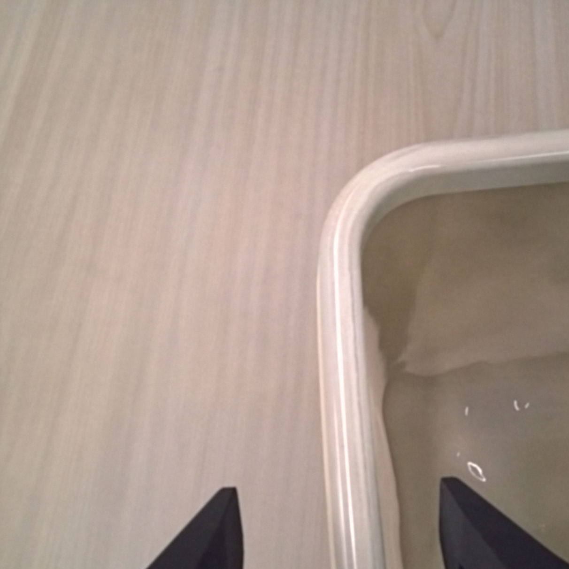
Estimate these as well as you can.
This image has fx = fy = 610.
| the surface at (3, 233) ahead of fingertips along the approach axis | 199 millimeters |
| fingertips to the surface at (225, 118) along approach axis | 243 millimeters |
| the surface at (283, 24) offset from fingertips | left by 17 millimeters, up by 88 millimeters, forward by 288 millimeters |
| Image up/down needed from the gripper axis for the surface at (225, 118) | up |
| L/R offset from the gripper to the surface at (225, 118) | left by 47 millimeters |
